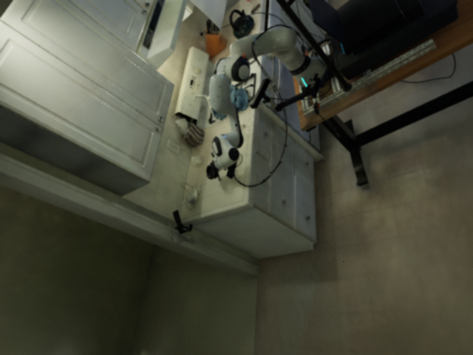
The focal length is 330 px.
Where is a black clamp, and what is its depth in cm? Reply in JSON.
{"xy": [181, 228], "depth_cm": 216.5}
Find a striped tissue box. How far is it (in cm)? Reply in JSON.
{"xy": [196, 133], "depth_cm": 250.3}
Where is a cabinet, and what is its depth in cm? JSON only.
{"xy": [33, 72], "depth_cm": 149.7}
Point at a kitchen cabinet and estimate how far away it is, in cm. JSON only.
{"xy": [301, 166], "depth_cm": 258.6}
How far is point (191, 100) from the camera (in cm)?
258.0
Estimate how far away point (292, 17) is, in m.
1.45
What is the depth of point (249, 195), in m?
1.94
